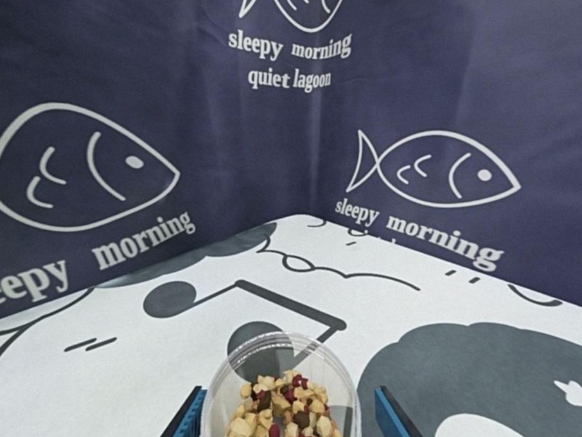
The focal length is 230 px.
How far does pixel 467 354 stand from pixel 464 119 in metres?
0.264

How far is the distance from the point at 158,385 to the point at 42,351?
0.127 meters

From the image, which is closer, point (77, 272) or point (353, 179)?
point (77, 272)

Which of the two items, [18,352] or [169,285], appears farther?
[169,285]

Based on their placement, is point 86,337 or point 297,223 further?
point 297,223

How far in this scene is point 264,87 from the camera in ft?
1.351

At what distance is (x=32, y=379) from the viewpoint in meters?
0.187

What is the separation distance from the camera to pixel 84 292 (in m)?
0.285

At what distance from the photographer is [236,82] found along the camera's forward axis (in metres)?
0.386

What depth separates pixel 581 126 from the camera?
230 millimetres

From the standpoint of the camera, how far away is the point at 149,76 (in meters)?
0.280

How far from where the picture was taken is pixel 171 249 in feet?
1.237

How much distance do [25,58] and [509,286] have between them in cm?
57.4

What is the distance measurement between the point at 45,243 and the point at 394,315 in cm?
39.3

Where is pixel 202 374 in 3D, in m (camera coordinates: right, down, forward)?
(-0.075, 0.130, 0.193)

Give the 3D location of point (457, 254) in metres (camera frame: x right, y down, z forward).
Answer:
(0.252, 0.053, 0.351)

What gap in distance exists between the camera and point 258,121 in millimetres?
428
